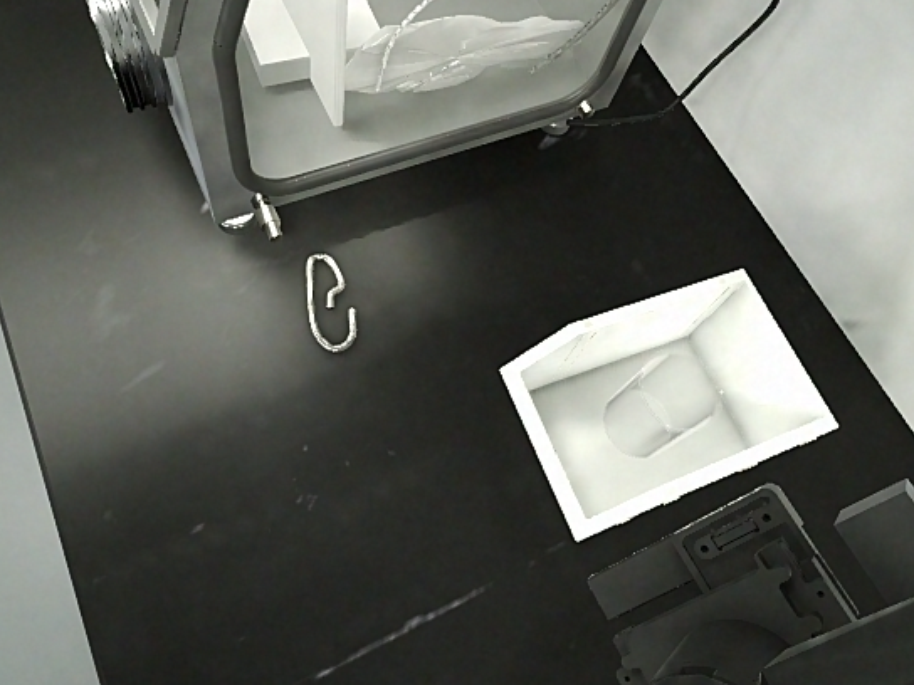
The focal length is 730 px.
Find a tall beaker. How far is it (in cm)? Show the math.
Position in the image: (694, 402)
Opposite edges: (620, 451), (707, 364)
Size in pixels = √((707 − 620)² + (451 − 364)²) = 123 px
Real size ≈ 11.1 cm
Depth = focal length × real size ÷ size in pixels = 730 × 11.1 ÷ 123 = 65.9 cm
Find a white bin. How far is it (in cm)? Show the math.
Position in the image: (568, 435)
Opposite edges: (536, 450), (786, 340)
Size in pixels = √((786 − 536)² + (450 − 340)²) = 273 px
Real size ≈ 23.2 cm
Depth = focal length × real size ÷ size in pixels = 730 × 23.2 ÷ 273 = 62.0 cm
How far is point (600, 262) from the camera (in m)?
0.74
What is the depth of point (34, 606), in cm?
119.7
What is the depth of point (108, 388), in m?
0.60
